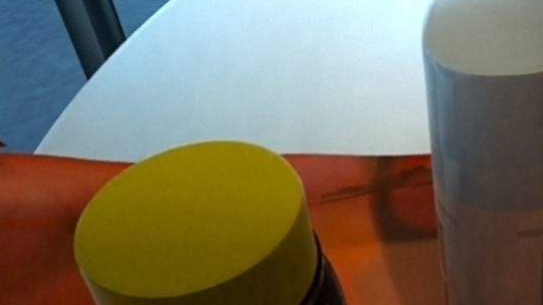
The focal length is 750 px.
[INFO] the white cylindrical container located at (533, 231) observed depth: 14.6 cm.
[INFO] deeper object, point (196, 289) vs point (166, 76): Point (166, 76).
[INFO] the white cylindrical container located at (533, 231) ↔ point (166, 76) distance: 27.0 cm.
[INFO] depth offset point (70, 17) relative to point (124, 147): 126.4 cm.
